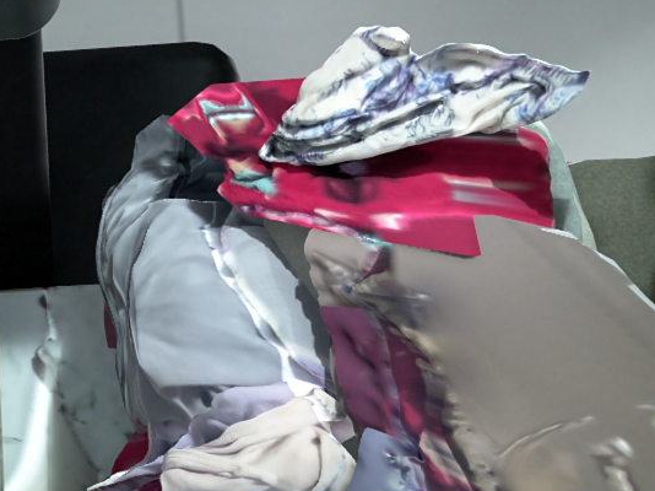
the printed cloth near x=357, y=90 to the grey garment near x=217, y=297 dist	17 centimetres
the brown cloth near x=623, y=411 z-depth	244 centimetres
the grey garment near x=217, y=297 observed depth	246 centimetres
point x=292, y=479 ↔ point x=483, y=285 distance	19 centimetres
the printed cloth near x=357, y=90 depth estimate	248 centimetres
